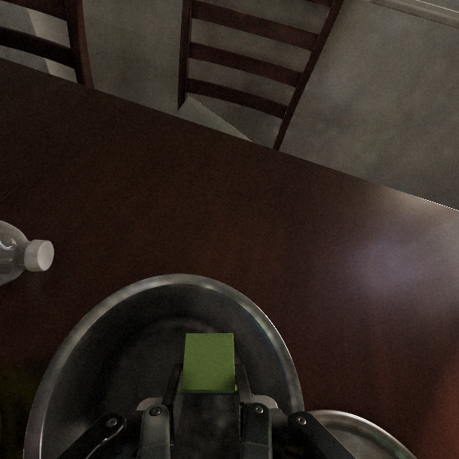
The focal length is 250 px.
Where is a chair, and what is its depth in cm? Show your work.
Pixel: (243, 19)
Edge pixels: (178, 67), (310, 75)
Span in the image = sqrt((310 - 178)^2 + (75 - 67)^2) = 132 px
Physical span ≈ 40.3 cm
Distance from the camera = focal length * physical span / span in the image = 250 * 40.3 / 132 = 76.3 cm
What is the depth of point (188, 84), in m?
0.819
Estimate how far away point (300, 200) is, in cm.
37.3
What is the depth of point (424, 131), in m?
0.817
